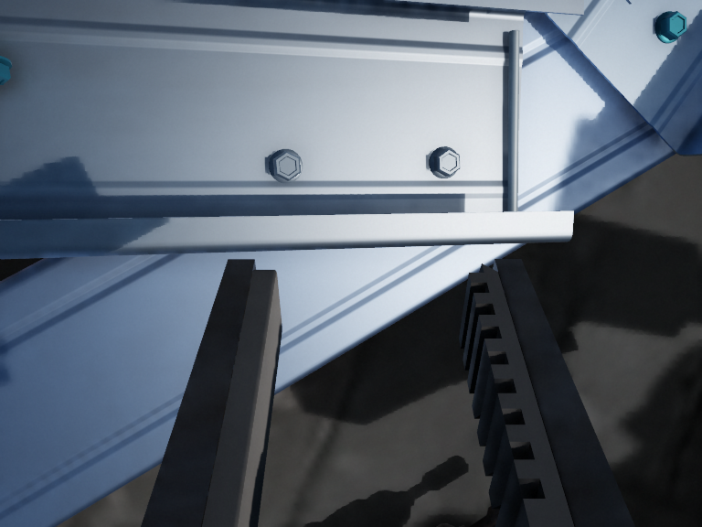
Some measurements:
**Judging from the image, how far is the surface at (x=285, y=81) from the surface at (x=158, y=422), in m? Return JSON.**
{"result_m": 0.114}

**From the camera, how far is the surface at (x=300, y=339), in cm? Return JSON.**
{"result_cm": 20.3}

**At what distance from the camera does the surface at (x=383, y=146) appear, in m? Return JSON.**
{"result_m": 0.197}

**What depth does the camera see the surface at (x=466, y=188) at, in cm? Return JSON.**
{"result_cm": 20.6}

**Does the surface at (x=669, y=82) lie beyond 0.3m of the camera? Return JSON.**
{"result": false}

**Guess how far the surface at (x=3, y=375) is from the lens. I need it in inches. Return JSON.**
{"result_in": 7.1}

